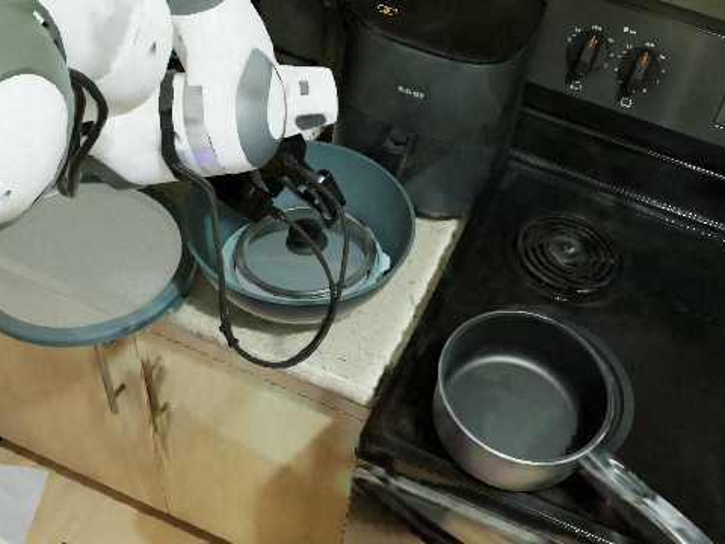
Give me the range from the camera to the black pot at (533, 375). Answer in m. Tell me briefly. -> Depth: 0.971 m.
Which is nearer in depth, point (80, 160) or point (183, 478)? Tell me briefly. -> I'd say point (80, 160).
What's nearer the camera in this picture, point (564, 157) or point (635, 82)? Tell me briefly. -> Point (635, 82), it seems.
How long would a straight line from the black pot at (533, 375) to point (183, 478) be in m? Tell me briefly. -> They're about 0.801 m apart.
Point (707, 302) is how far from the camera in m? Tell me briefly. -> The camera is 1.101 m from point (707, 302).
